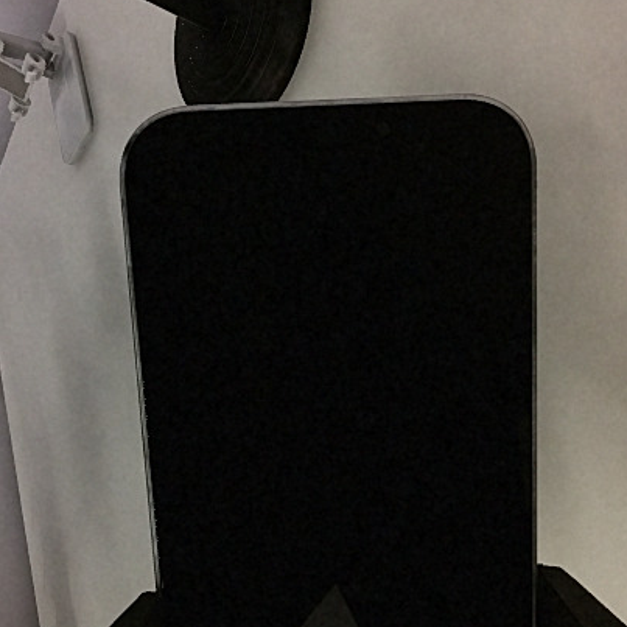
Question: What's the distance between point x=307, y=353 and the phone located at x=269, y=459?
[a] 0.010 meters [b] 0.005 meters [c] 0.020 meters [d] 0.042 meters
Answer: [c] 0.020 meters

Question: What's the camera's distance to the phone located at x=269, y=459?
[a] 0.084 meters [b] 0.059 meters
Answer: [a] 0.084 meters

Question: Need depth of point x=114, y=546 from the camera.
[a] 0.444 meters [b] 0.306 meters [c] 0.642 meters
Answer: [a] 0.444 meters

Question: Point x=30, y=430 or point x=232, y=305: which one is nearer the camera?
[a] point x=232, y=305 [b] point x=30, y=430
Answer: [a] point x=232, y=305

